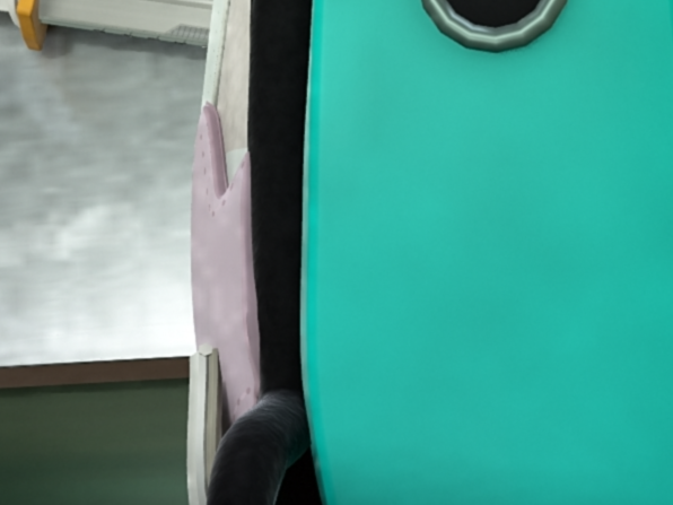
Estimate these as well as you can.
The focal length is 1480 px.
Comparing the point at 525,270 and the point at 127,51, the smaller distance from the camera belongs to the point at 525,270.
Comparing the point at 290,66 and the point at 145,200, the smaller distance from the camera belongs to the point at 290,66.
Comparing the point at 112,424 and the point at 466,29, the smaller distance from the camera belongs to the point at 466,29.
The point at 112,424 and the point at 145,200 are 5.5 centimeters apart.
